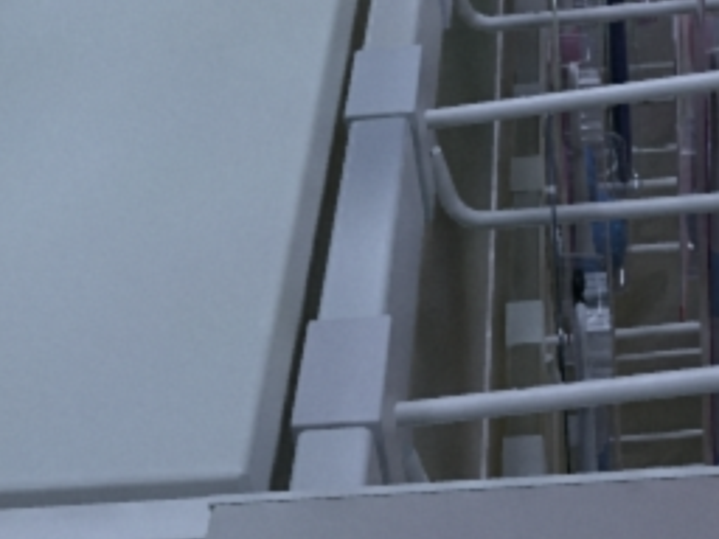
By what amount is point x=327, y=366 deeper than point x=669, y=501? (in centimeters)
Answer: 6.3 cm.
By what amount is point x=332, y=273 deeper than point x=155, y=537? (in centimeters)
Answer: 7.5 cm.
I want to know how far point x=327, y=237 is from the camera. (in centimeters)
Answer: 43.5 cm.
